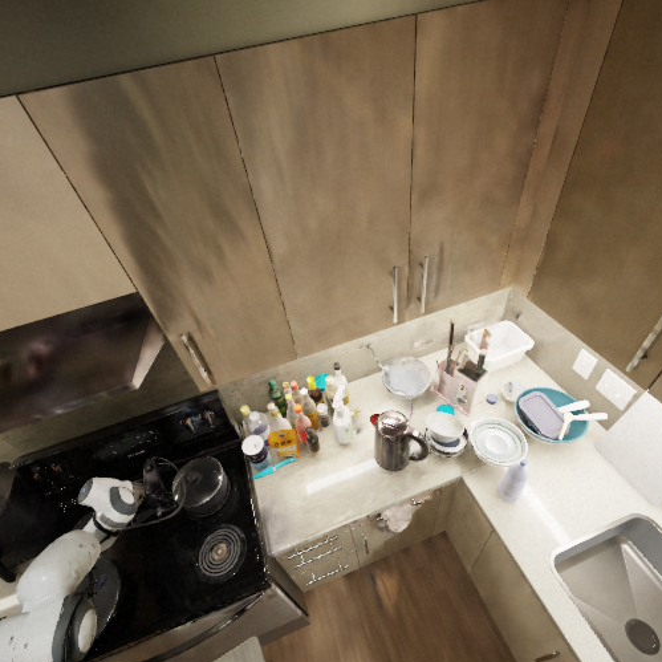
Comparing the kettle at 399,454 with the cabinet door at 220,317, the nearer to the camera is the cabinet door.
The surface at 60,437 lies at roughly 1.39 meters from the camera.
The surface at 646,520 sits 1.20 meters from the camera.
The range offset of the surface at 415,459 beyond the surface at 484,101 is 0.57 meters.
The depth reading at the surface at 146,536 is 1.31 meters.
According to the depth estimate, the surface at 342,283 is 1.01 meters from the camera.
